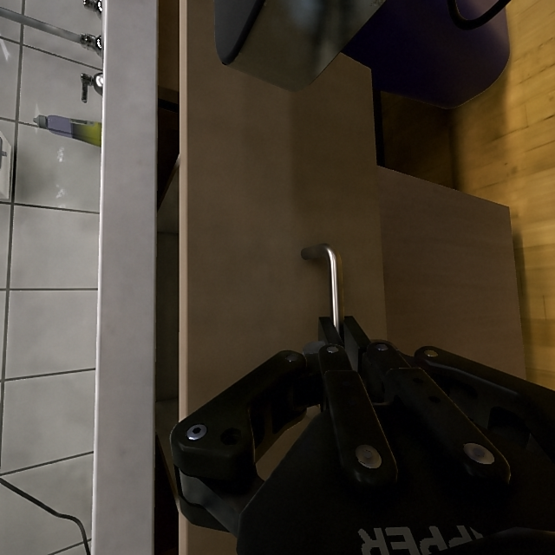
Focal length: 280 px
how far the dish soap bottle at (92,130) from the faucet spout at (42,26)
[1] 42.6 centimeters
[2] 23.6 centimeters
2
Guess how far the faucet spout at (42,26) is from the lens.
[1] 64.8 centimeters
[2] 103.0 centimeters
1
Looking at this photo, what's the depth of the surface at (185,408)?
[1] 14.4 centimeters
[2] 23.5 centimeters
1
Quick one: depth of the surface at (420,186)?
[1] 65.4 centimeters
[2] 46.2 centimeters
2
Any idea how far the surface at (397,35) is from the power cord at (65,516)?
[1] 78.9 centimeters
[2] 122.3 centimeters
2
